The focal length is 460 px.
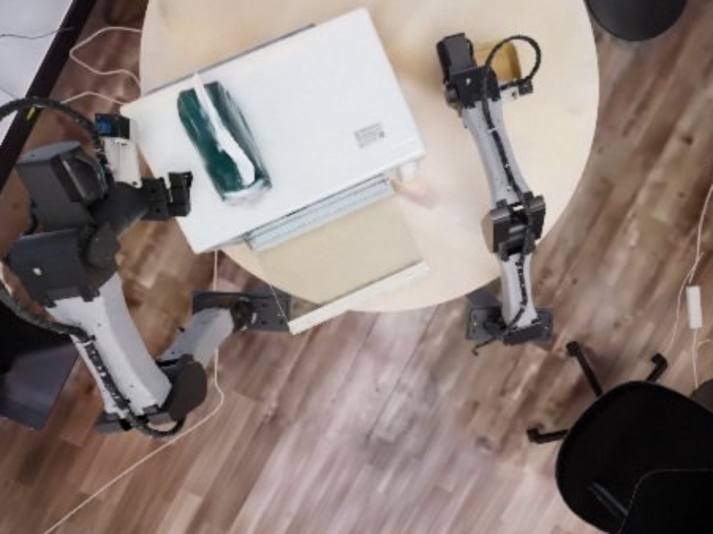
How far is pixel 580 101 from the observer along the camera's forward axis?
1001mm

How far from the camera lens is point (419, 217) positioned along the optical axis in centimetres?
105.9

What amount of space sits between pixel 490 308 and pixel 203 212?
642 millimetres

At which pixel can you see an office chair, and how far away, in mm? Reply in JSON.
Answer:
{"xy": [634, 439], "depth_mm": 1364}

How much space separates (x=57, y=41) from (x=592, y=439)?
7.238ft

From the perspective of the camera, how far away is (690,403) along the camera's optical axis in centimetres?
133.7

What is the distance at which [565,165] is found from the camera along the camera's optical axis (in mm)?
1018

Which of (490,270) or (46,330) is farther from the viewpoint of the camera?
(46,330)

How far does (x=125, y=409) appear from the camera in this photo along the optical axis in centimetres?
62.8

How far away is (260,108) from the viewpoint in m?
0.790

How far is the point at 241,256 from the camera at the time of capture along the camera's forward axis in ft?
3.616

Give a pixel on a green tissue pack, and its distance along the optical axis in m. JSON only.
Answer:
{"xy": [220, 127], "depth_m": 0.679}

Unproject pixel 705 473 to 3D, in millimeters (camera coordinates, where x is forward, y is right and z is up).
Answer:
(886, 760, -449)

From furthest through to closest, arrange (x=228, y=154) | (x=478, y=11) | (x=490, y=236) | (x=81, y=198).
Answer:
(x=478, y=11)
(x=490, y=236)
(x=228, y=154)
(x=81, y=198)

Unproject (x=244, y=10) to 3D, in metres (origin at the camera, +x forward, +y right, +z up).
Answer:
(1.048, -0.224, 0.549)

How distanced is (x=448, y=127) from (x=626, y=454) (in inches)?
46.90

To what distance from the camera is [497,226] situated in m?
0.713

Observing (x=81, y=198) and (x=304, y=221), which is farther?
(x=304, y=221)

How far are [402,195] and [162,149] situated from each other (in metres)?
0.481

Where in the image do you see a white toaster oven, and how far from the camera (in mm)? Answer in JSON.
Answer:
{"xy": [337, 225], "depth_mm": 1042}
